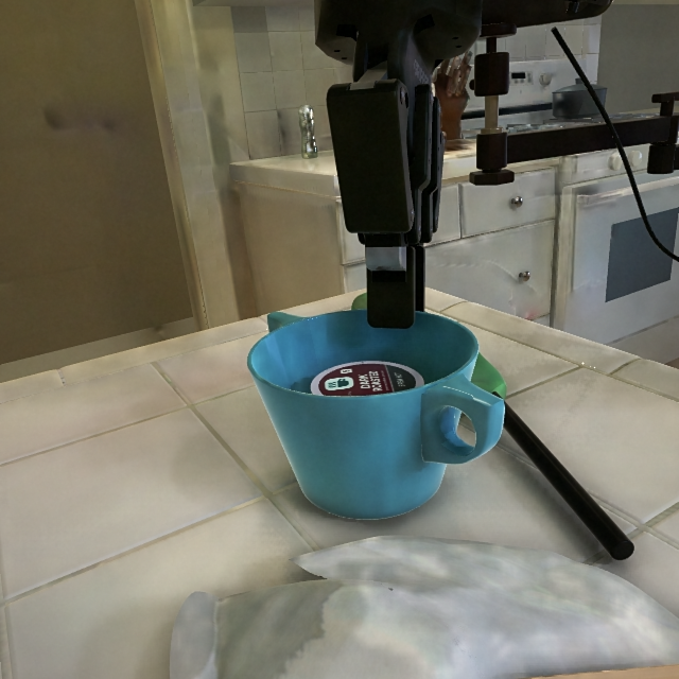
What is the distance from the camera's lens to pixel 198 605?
19.3 cm

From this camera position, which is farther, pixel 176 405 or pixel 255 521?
pixel 176 405

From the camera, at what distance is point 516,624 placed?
169mm

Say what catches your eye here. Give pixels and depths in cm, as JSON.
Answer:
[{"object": "blue cup", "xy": [393, 475], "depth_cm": 23.9}, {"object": "green lighter", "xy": [567, 490], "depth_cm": 24.6}]

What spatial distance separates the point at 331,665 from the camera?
146 millimetres

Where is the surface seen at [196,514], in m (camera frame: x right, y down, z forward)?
(-0.063, 0.077, 0.269)

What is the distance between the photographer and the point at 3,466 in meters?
0.321

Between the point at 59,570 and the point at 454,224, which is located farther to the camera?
the point at 454,224

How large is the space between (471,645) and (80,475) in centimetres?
22.5

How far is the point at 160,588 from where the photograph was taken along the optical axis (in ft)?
0.750

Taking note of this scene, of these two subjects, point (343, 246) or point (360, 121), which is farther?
point (343, 246)

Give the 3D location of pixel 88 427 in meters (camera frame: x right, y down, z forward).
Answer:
(-0.145, 0.051, 0.353)

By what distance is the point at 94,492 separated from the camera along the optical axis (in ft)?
0.953

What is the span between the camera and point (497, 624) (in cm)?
16.9

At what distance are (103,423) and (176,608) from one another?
0.165 m

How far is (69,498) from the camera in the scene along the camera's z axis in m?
0.288

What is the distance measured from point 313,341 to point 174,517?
0.338 feet

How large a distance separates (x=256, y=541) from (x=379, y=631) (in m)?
0.107
